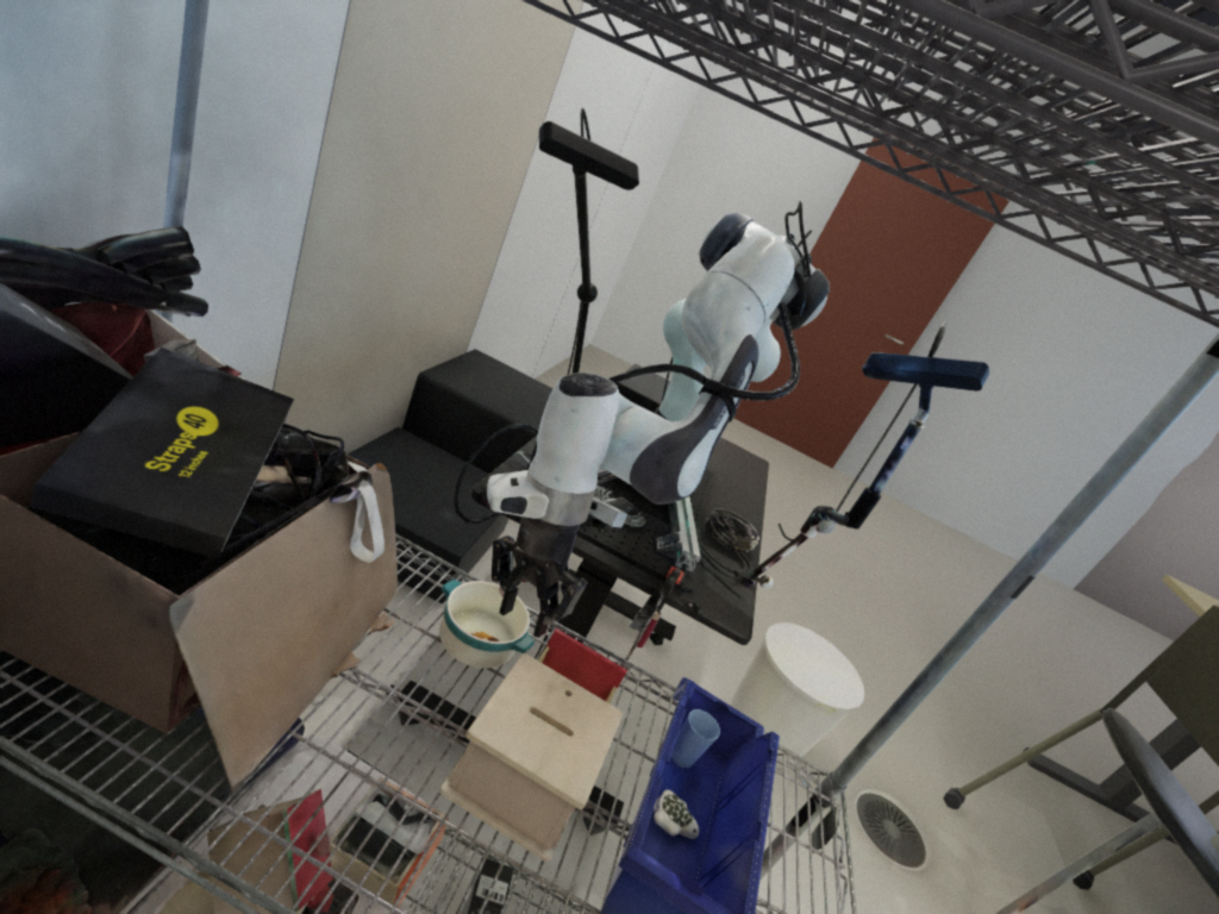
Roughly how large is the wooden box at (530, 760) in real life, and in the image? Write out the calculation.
Actual size ≈ 25.2 cm
Opposite edges: (489, 825), (599, 653)
Size in pixels = sqrt((599 - 489)^2 + (825 - 653)^2) = 204 px
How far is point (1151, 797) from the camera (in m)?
1.513
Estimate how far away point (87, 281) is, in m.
0.814
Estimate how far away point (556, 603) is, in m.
0.857
